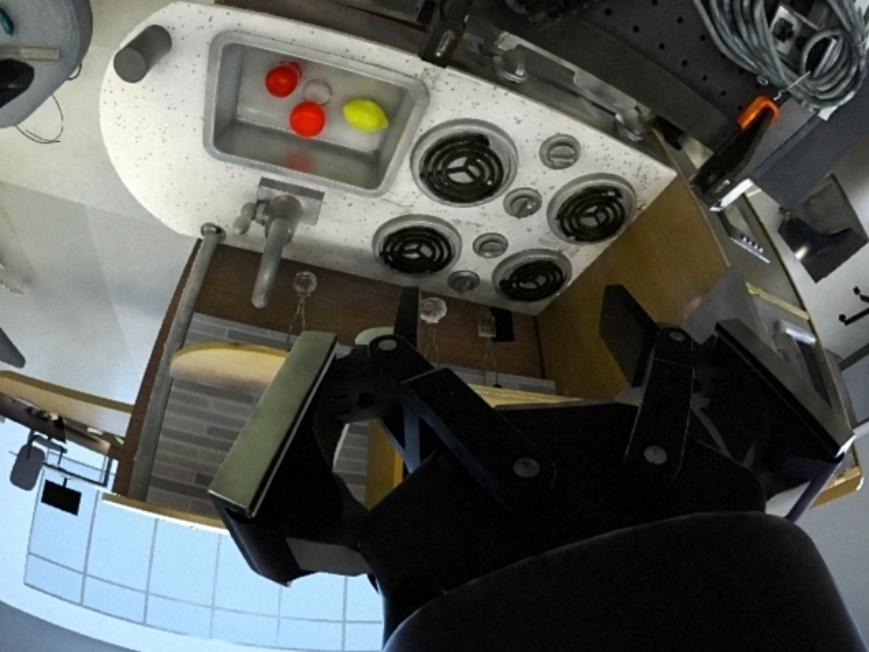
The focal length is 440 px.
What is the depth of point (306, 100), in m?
0.528
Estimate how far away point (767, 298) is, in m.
0.439
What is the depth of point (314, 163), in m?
0.554
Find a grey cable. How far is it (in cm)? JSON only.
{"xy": [845, 86], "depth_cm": 18.6}
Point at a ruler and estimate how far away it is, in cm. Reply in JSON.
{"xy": [23, 52], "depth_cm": 42.1}
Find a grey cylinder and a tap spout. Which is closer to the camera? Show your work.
Grey cylinder: at (153, 45), depth ≈ 35.3 cm
Tap spout: at (271, 261), depth ≈ 41.8 cm
Depths: 35.3 < 41.8
Answer: grey cylinder
